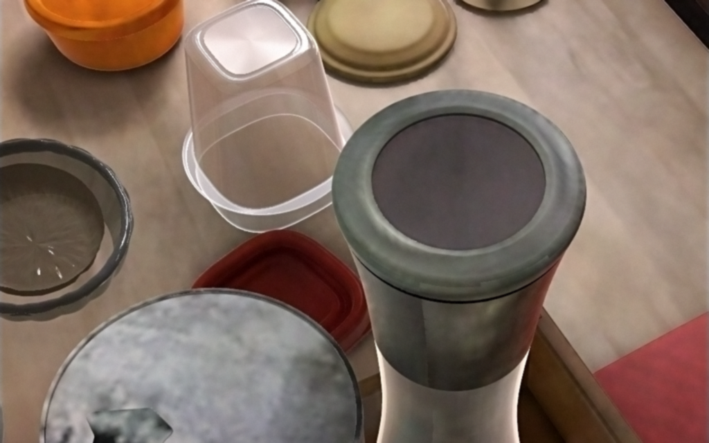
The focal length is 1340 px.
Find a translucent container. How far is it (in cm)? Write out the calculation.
Pixel: (258, 61)
Endpoints: (212, 16), (299, 221)
Size in the image = sqrt((299 - 212)^2 + (221 - 16)^2) = 223 px
True size: about 9.7 cm
Depth = focal length * true size / size in the image = 1340 * 9.7 / 223 = 58.3 cm
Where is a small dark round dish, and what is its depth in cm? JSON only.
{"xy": [52, 183], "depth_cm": 59.3}
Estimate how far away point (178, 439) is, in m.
0.35
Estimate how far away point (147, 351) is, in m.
0.37
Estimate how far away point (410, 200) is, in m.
0.33
